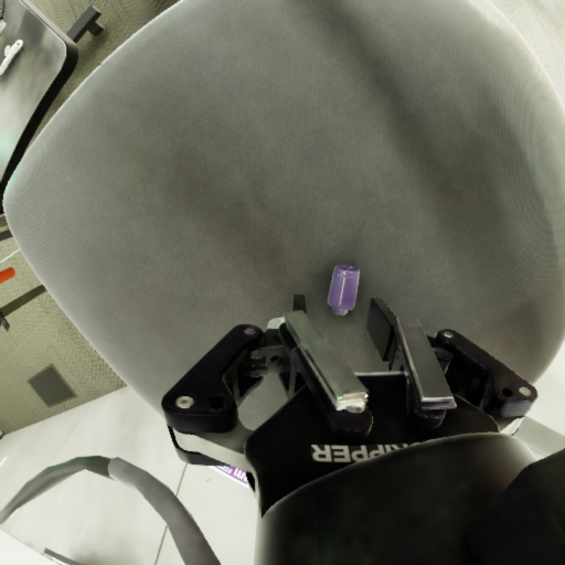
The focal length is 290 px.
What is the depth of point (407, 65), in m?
0.136
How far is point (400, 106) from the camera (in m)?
0.147
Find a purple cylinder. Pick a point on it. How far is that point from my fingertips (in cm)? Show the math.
Where the fingertips would meet: pixel (336, 309), depth ≈ 17.4 cm
Purple cylinder: pixel (343, 278), depth ≈ 17.2 cm
Ahead = object depth − fingertip depth = 17.2 − 17.4 = -0.2 cm
Right of the fingertips ≈ 0.4 cm
Down from the fingertips ≈ -1.9 cm
Distance = √(ahead² + right² + down²) = √((-0.2)² + 0.4² + (-1.9)²) = 2.0 cm
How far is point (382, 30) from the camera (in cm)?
12.7
